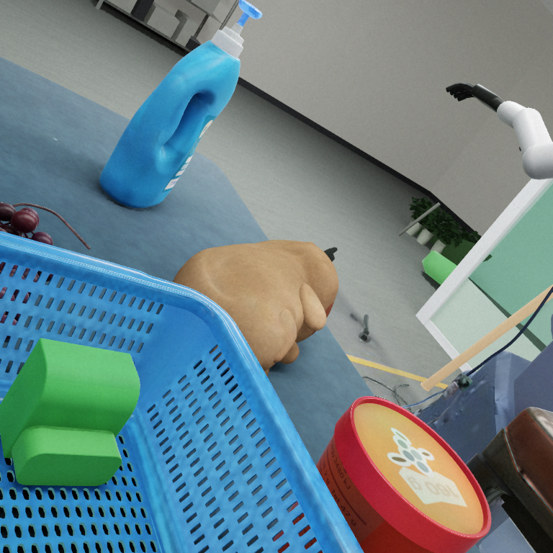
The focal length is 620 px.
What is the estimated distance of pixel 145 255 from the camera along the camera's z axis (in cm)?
70.1

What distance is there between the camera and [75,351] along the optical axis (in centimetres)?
38.1

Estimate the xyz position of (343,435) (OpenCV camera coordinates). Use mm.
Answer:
(42, 102, 398)

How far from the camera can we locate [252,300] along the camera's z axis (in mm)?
580

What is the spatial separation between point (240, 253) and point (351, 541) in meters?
0.349

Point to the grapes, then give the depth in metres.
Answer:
[23,225], 0.524 metres

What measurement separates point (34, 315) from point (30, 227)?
0.513ft

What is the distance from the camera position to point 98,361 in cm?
38.6

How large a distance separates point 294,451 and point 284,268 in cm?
30.0

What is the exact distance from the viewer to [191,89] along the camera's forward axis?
2.373ft

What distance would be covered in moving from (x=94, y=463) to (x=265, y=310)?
0.242 metres

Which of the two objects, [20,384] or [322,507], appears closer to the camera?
[322,507]

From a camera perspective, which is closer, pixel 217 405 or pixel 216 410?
pixel 216 410

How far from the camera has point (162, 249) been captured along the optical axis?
74.0 cm

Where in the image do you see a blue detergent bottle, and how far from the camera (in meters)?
(216, 74), 0.731 meters

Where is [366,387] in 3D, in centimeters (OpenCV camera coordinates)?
(11.2, 13.7, 77.1)

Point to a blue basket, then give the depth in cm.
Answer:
(186, 333), 45.7 cm

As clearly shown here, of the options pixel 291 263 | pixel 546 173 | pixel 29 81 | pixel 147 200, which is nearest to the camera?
pixel 291 263

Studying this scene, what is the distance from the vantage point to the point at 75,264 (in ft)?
1.299

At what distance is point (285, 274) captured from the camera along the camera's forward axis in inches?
25.32

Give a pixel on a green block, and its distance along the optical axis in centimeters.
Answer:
[62, 417], 36.8 centimeters
